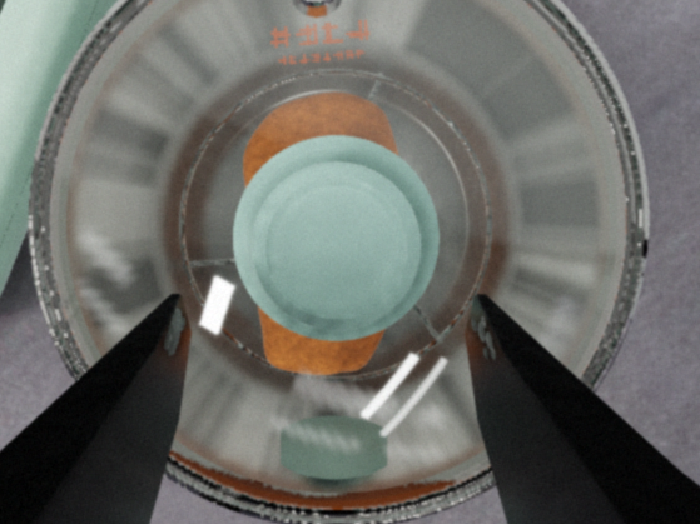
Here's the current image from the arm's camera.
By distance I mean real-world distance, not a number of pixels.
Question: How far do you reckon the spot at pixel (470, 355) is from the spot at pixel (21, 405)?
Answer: Approx. 237 mm

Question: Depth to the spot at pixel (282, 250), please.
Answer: Approx. 88 mm

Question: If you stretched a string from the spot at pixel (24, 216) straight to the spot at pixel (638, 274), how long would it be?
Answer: Approx. 215 mm

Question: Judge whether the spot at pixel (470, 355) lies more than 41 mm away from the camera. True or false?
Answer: True

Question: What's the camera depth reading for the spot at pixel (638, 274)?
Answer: Approx. 132 mm

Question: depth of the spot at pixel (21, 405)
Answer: Approx. 233 mm

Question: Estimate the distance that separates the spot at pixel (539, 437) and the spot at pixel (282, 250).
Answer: Approx. 50 mm

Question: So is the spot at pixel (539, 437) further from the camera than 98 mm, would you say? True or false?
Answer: False

